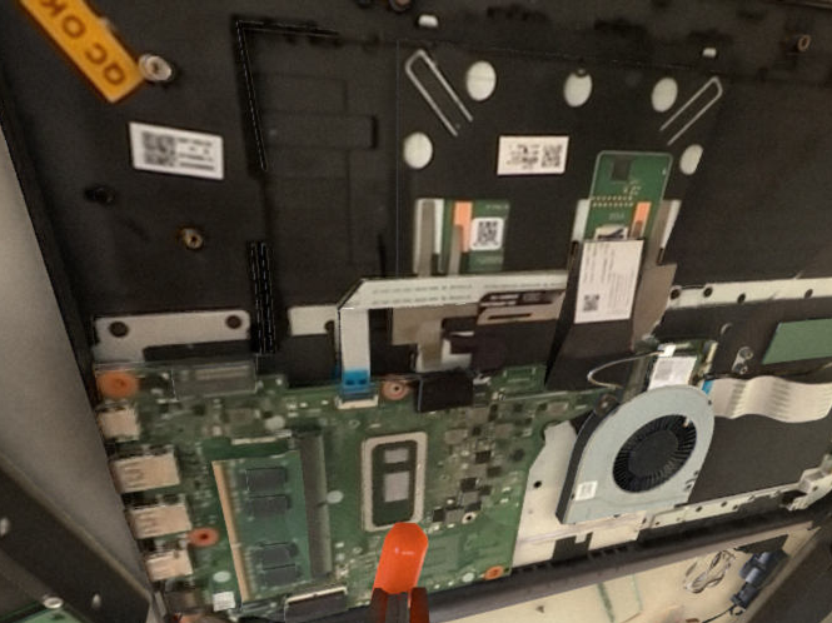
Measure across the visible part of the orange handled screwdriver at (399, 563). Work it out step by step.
Real span ≈ 2.0 cm
Endpoints: (391, 594), (411, 523)
Apparent span = √((411 − 391)² + (594 − 523)²) = 74 px
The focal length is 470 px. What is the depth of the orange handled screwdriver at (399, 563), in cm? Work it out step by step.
Depth = focal length × real span / apparent span = 470 × 2.0 / 74 = 12.7 cm
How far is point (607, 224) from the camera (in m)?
0.157
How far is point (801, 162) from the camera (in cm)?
16.9
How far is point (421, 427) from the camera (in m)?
0.170
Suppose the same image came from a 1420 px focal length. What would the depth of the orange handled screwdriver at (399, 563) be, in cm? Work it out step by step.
Depth = focal length × real span / apparent span = 1420 × 2.0 / 74 = 38.4 cm
